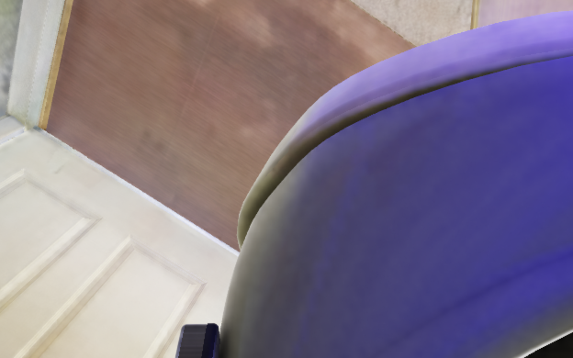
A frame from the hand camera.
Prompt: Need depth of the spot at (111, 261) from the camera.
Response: Approx. 1.33 m.

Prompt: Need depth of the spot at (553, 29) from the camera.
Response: Approx. 0.09 m.

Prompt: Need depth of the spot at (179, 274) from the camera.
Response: Approx. 1.42 m.

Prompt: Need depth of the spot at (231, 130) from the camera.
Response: Approx. 1.42 m.

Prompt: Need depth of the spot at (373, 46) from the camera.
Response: Approx. 1.19 m.

